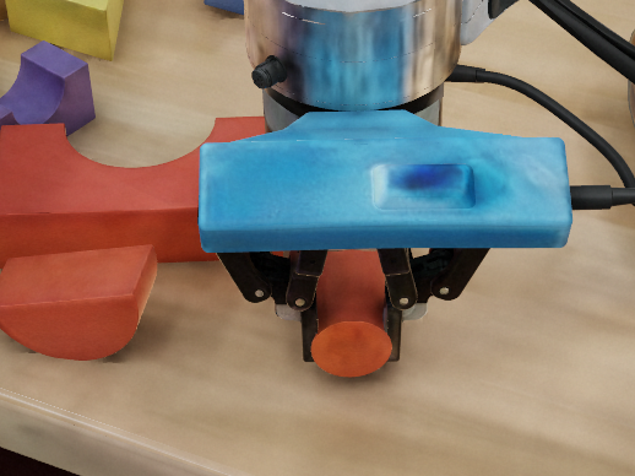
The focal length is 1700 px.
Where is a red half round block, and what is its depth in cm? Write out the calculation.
Location: (83, 301)
Edge pixels: (67, 252), (77, 360)
Span in the image = sqrt((77 - 67)**2 + (360 - 252)**2) = 108 px
Physical span ~ 5.3 cm
Depth = focal length * physical span / span in the image = 1700 * 5.3 / 108 = 83.4 cm
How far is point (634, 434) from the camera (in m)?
0.779
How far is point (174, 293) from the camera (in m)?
0.859
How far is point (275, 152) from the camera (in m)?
0.629
